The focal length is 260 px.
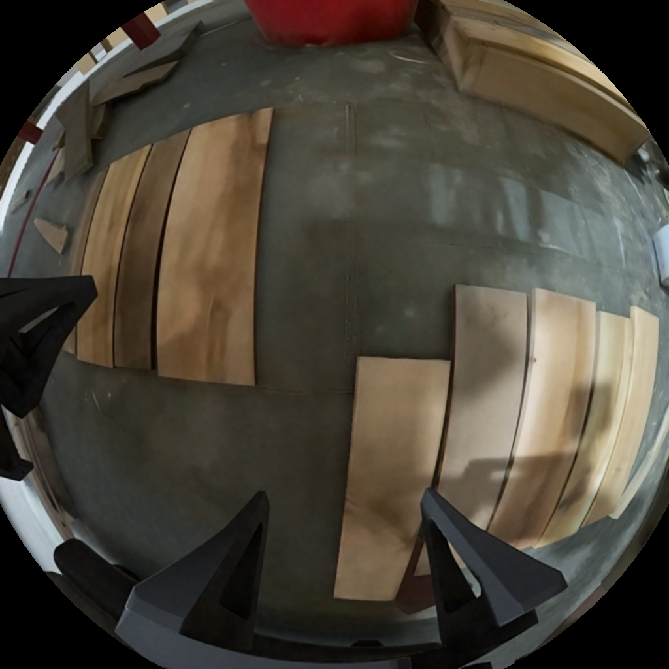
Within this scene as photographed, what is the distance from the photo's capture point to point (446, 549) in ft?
0.252

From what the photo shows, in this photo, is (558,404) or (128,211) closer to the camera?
(558,404)

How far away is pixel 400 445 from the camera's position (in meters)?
0.139

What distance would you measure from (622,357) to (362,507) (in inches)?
9.71

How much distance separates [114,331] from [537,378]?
1.059 ft

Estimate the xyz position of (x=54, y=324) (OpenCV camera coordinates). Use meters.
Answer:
(-0.148, -0.005, 0.079)

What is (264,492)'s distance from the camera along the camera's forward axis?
0.323 feet

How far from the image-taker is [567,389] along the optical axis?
12.8 cm

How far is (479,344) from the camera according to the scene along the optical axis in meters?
0.135

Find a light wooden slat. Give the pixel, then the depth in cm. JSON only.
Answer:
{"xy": [386, 515], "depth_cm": 13.9}

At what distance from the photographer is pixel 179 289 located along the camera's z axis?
0.506ft

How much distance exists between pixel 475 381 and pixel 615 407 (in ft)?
0.536

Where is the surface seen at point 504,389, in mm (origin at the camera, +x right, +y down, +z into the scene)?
(105, 34, 133)

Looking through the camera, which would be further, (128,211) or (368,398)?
(128,211)

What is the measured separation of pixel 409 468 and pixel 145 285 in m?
0.225

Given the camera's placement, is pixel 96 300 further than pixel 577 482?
Yes

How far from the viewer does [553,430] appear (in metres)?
0.128

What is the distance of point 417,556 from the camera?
0.460 feet
